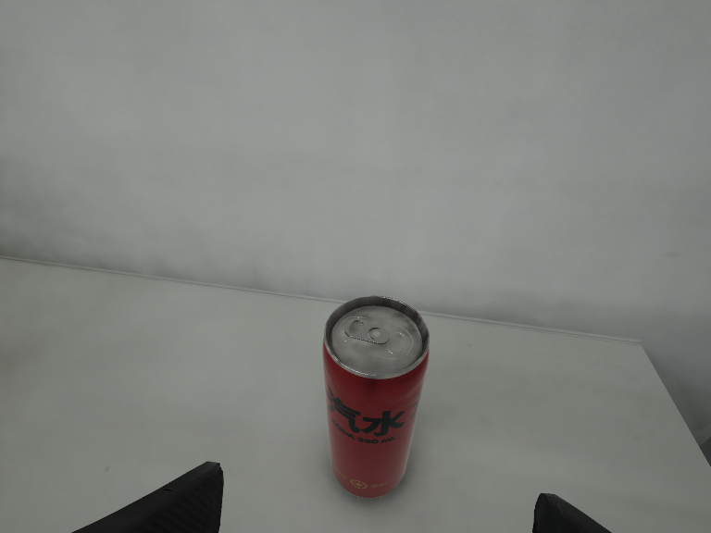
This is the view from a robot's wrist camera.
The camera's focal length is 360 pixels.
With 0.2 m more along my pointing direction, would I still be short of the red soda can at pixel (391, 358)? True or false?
False.
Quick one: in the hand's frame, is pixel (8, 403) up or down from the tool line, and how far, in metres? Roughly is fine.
0.05 m down.
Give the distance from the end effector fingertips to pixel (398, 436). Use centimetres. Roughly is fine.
Around 11 cm.
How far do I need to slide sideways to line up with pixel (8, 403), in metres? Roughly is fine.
0.32 m to the left.
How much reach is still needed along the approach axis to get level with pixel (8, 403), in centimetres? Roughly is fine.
Around 19 cm.
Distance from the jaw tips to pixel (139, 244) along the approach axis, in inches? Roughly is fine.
Around 12 in.
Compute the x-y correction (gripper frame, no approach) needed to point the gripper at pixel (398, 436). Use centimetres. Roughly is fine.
1 cm to the right, 3 cm down.
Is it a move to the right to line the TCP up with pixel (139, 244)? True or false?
False.
